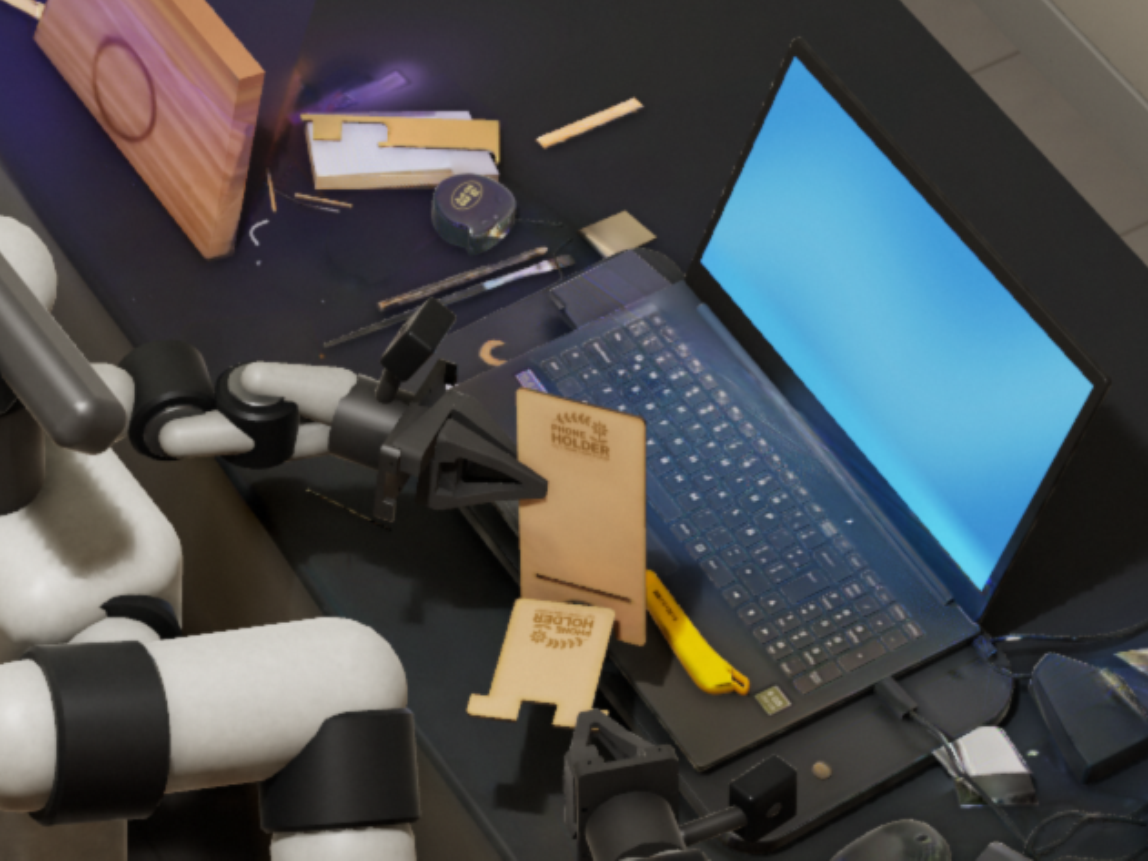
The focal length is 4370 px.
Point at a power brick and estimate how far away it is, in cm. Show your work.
Location: (1085, 739)
Opposite edges: (1065, 657), (1123, 766)
Size in pixels = √((1123 − 1065)² + (766 − 657)²) = 123 px
Actual size ≈ 8.5 cm
Distance = focal length × actual size / size in pixels = 4370 × 8.5 / 123 = 302.0 cm
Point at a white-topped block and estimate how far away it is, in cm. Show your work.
Location: (330, 164)
Opposite edges: (309, 155), (488, 155)
Size in pixels = 488 − 309 = 179 px
Actual size ≈ 13.6 cm
Distance = focal length × actual size / size in pixels = 4370 × 13.6 / 179 = 332.0 cm
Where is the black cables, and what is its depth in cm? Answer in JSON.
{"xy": [1028, 849], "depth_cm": 293.3}
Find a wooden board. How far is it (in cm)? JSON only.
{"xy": [126, 71], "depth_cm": 327.1}
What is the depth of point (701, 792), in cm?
293.9
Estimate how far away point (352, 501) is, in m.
3.116
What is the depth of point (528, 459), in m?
2.862
